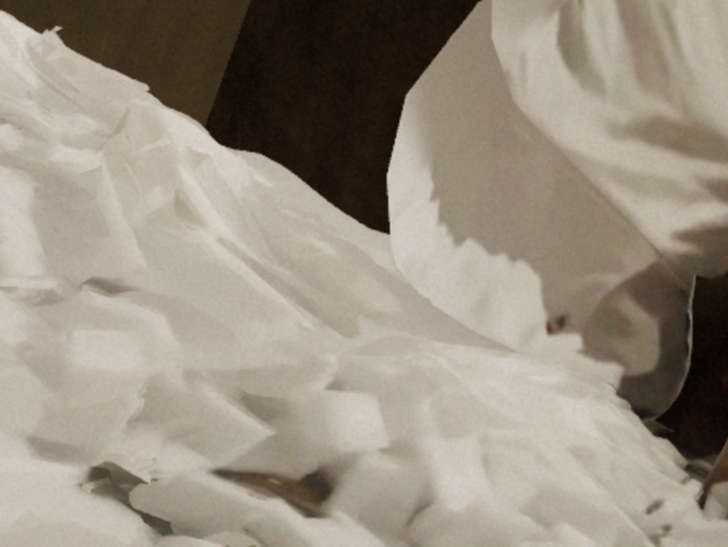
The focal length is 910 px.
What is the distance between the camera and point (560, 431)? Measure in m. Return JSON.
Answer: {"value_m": 1.412}
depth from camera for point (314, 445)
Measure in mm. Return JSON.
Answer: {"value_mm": 1089}
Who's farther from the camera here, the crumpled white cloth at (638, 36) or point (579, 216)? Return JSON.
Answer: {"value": "point (579, 216)"}
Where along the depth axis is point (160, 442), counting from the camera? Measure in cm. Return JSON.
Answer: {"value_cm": 95.2}
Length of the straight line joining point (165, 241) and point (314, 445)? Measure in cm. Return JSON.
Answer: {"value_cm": 36.9}
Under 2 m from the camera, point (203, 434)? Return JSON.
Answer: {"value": true}
